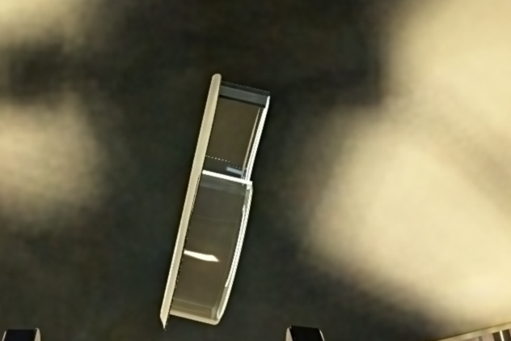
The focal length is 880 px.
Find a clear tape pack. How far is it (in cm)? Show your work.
Location: (191, 270)
Endpoints: (192, 319), (243, 85)
Size in the image = √((243 - 192)² + (319 - 85)²) = 239 px
Real size ≈ 9.4 cm
Distance = focal length × real size / size in the image = 880 × 9.4 / 239 = 34.6 cm
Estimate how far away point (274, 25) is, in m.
0.384
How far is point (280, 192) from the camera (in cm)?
37.6
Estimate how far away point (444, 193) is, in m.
0.376
